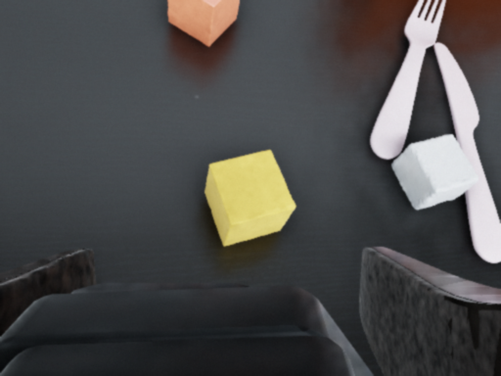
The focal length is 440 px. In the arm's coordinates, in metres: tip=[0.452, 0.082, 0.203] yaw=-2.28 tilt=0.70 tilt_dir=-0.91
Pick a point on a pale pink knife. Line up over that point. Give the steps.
Pale pink knife: pixel (483, 239)
Spot straight below the gripper: (202, 329)
Offset right in the image ≈ 0.166 m
Offset up in the image ≈ 0.055 m
Image right, in the arm's axes = (cos(yaw), sin(yaw)) = (cos(-2.28), sin(-2.28)) = (-0.651, -0.759)
Image up, in the arm's axes = (-sin(yaw), cos(yaw)) = (0.759, -0.651)
Move = offset right × image right + offset up × image up = 0.166 × (-0.651, -0.759) + 0.055 × (0.759, -0.651) = (-0.066, -0.162) m
New position = tip + move = (0.452, 0.082) + (-0.066, -0.162) = (0.386, -0.080) m
Length of the move = √((-0.066)² + (-0.162)²) = 0.175 m
Lined up before the move (within 0.02 m)? 0.175 ≥ 0.02, so no
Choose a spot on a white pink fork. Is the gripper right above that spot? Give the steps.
White pink fork: pixel (392, 127)
Spot straight below the gripper: (202, 329)
Offset right in the image ≈ 0.119 m
Offset up in the image ≈ 0.130 m
Image right, in the arm's axes = (cos(yaw), sin(yaw)) = (cos(-2.28), sin(-2.28)) = (-0.651, -0.759)
Image up, in the arm's axes = (-sin(yaw), cos(yaw)) = (0.759, -0.651)
Move = offset right × image right + offset up × image up = 0.119 × (-0.651, -0.759) + 0.130 × (0.759, -0.651) = (0.021, -0.175) m
New position = tip + move = (0.452, 0.082) + (0.021, -0.175) = (0.473, -0.093) m
Length of the move = √(0.021² + (-0.175)²) = 0.176 m
Lined up (within 0.02 m)? 0.176 ≥ 0.02, so no
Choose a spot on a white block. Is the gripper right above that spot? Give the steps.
White block: pixel (431, 170)
Spot straight below the gripper: (202, 329)
Offset right in the image ≈ 0.127 m
Offset up in the image ≈ 0.088 m
Image right, in the arm's axes = (cos(yaw), sin(yaw)) = (cos(-2.28), sin(-2.28)) = (-0.651, -0.759)
Image up, in the arm's axes = (-sin(yaw), cos(yaw)) = (0.759, -0.651)
Move = offset right × image right + offset up × image up = 0.127 × (-0.651, -0.759) + 0.088 × (0.759, -0.651) = (-0.016, -0.154) m
New position = tip + move = (0.452, 0.082) + (-0.016, -0.154) = (0.436, -0.072) m
Length of the move = √((-0.016)² + (-0.154)²) = 0.155 m
Lined up (within 0.02 m)? 0.155 ≥ 0.02, so no
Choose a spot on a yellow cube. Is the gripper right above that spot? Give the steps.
Yellow cube: pixel (232, 185)
Spot straight below the gripper: (202, 329)
Offset right in the image ≈ 0.010 m
Offset up in the image ≈ 0.065 m
Image right, in the arm's axes = (cos(yaw), sin(yaw)) = (cos(-2.28), sin(-2.28)) = (-0.651, -0.759)
Image up, in the arm's axes = (-sin(yaw), cos(yaw)) = (0.759, -0.651)
Move = offset right × image right + offset up × image up = 0.010 × (-0.651, -0.759) + 0.065 × (0.759, -0.651) = (0.043, -0.050) m
New position = tip + move = (0.452, 0.082) + (0.043, -0.050) = (0.495, 0.032) m
Length of the move = √(0.043² + (-0.050)²) = 0.066 m
Lined up (within 0.02 m)? 0.066 ≥ 0.02, so no
